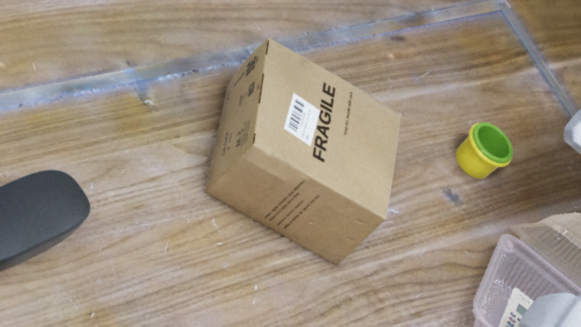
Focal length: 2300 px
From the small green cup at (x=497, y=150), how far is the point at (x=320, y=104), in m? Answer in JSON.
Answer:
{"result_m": 0.3}
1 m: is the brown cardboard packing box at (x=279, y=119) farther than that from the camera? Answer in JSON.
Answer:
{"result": true}
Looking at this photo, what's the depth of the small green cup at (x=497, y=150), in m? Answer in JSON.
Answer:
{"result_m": 2.4}
